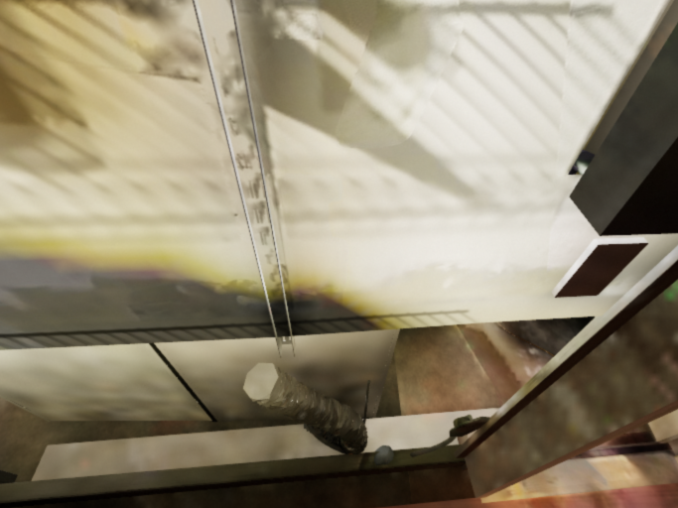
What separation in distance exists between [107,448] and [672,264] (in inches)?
73.14

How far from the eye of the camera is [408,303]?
49.8cm

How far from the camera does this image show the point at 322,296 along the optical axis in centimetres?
46.9

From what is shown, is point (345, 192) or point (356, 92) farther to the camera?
point (345, 192)

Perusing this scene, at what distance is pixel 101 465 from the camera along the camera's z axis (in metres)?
1.398

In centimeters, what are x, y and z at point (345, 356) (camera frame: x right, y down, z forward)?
(2.4, 31.9, 108.2)

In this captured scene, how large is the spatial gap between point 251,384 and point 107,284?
0.611 metres

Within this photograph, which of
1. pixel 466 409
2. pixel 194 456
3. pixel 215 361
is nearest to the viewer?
pixel 215 361

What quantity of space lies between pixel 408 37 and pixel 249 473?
1.492 m

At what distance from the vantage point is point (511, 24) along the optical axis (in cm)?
24.4

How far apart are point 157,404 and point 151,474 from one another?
242 millimetres

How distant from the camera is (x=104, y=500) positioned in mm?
1352

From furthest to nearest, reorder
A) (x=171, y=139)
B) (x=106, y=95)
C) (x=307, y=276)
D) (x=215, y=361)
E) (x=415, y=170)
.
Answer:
1. (x=215, y=361)
2. (x=307, y=276)
3. (x=415, y=170)
4. (x=171, y=139)
5. (x=106, y=95)

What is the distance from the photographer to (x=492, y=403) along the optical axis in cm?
159.2

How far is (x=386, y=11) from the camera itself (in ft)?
0.767

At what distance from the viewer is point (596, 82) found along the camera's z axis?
27.8cm

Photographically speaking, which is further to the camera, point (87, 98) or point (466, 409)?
point (466, 409)

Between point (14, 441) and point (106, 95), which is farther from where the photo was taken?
point (14, 441)

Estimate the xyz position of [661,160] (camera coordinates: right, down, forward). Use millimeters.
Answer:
(233, -67, 242)

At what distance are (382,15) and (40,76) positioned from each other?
24.1 cm

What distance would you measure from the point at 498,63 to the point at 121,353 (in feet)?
3.882

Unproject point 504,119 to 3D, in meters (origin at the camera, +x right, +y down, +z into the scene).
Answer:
(0.144, -0.116, 0.297)

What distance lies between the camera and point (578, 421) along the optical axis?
680 mm
